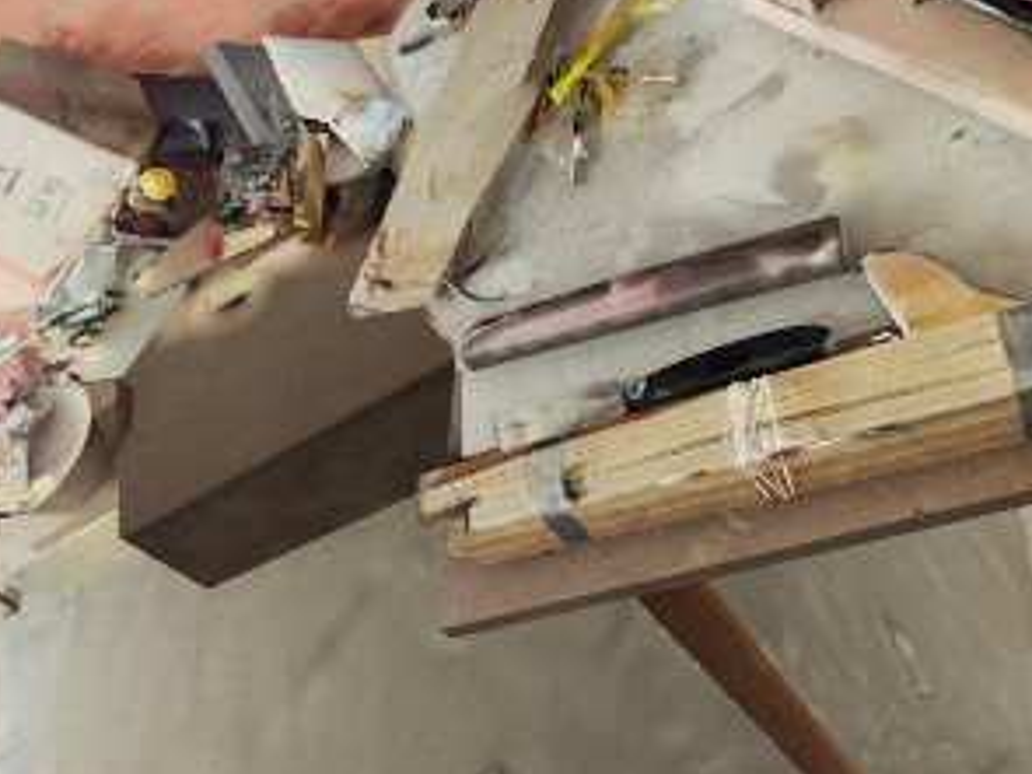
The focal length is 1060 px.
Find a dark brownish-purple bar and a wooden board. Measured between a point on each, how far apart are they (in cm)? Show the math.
Dark brownish-purple bar: at (624, 302), depth ~ 64.1 cm
Wooden board: at (453, 169), depth ~ 79.3 cm
Difference across the image ~ 15.8 cm
Depth difference = 79.3 - 64.1 = 15.2 cm
Distance = sqrt(difference across the image**2 + depth difference**2) = sqrt(15.8**2 + 15.2**2) = 21.9 cm
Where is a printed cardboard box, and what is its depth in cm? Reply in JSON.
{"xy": [33, 159], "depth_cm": 178.6}
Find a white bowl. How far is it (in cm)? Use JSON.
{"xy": [33, 446], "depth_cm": 210.7}
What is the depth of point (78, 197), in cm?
179.8
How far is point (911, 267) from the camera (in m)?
0.56
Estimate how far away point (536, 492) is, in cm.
58.9
